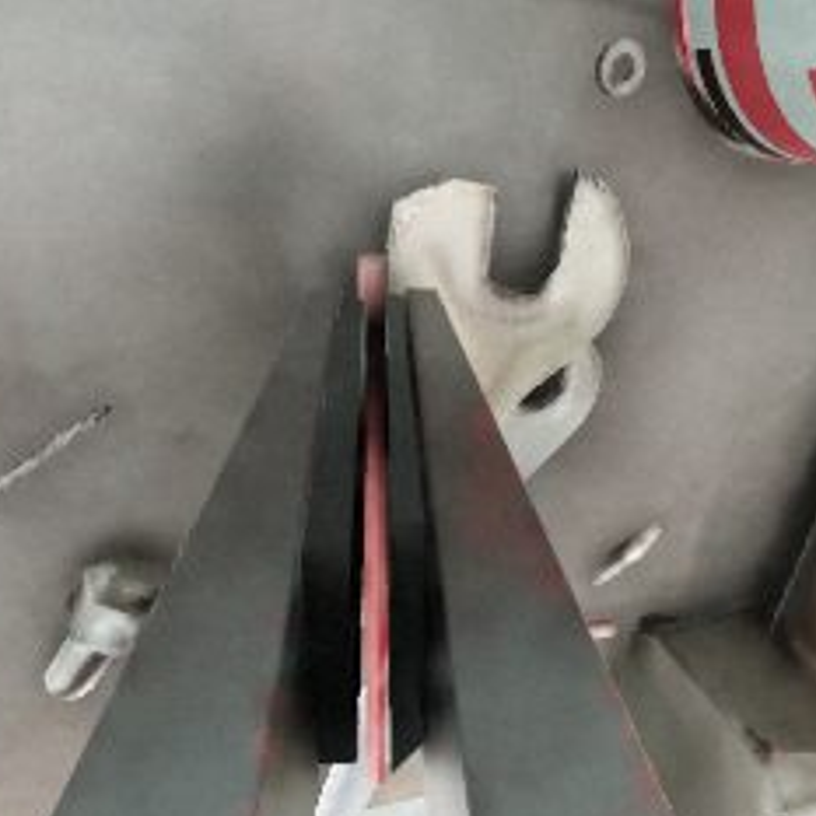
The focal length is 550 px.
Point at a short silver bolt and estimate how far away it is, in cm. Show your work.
Location: (103, 621)
Edges: (61, 699), (132, 557)
Size in pixels = sqrt((132 - 61)^2 + (699 - 557)^2) = 159 px
Real size: about 2.9 cm
Depth = focal length * real size / size in pixels = 550 * 2.9 / 159 = 10.0 cm
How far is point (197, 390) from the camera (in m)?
0.10
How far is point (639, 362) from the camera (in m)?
0.13
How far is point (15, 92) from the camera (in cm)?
7.8
